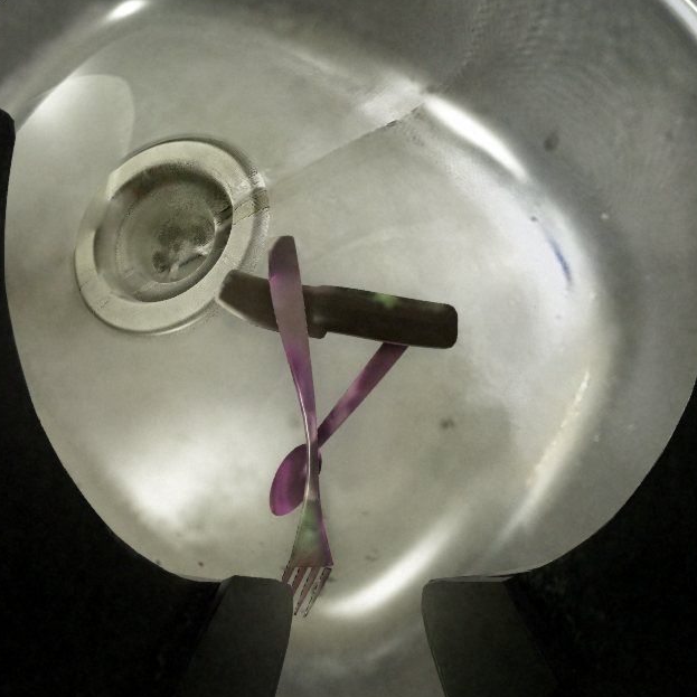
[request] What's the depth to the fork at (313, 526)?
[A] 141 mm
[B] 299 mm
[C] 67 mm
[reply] A
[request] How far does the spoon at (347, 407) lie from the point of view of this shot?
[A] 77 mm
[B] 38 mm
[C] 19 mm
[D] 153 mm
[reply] D
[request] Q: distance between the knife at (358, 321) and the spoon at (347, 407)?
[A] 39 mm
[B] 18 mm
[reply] A
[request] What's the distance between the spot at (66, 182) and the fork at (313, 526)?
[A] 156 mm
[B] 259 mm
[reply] B
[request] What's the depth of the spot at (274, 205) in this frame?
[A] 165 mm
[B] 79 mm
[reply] A
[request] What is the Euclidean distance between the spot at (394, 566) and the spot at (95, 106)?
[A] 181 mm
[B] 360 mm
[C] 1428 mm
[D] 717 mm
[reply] B
